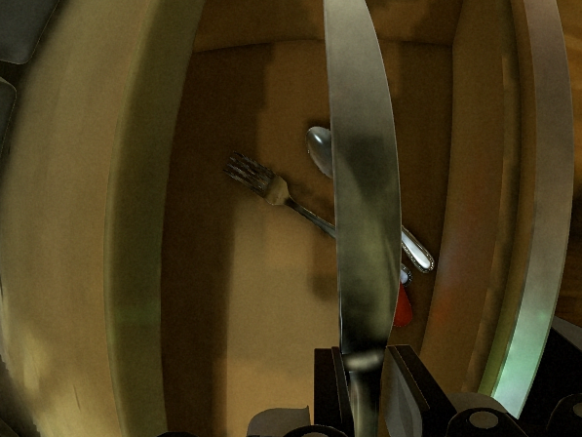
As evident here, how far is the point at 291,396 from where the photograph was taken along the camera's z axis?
0.30m

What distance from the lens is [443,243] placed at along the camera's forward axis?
24.2 centimetres

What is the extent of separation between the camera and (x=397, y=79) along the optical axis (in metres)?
0.26

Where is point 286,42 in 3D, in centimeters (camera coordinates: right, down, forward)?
(-0.8, -18.6, 30.0)

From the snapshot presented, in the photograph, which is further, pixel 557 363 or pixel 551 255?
pixel 557 363

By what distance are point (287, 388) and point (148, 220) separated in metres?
0.28

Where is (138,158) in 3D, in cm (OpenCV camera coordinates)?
(-4.5, -1.8, 8.6)

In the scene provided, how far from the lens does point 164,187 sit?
0.10 m

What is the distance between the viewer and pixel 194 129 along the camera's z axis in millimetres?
337

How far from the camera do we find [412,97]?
259 mm

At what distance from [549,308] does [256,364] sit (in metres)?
0.29

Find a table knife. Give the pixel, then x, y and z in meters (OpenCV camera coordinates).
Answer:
(361, 207), at (0.017, -0.003, 0.076)

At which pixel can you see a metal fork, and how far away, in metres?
[279, 187], 0.296 metres

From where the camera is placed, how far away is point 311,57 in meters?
0.29

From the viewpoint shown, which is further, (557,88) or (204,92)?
(204,92)

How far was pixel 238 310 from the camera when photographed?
31.9 centimetres

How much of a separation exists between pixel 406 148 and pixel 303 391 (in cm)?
26.0

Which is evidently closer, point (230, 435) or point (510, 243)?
point (510, 243)

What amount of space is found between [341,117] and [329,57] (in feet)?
0.06
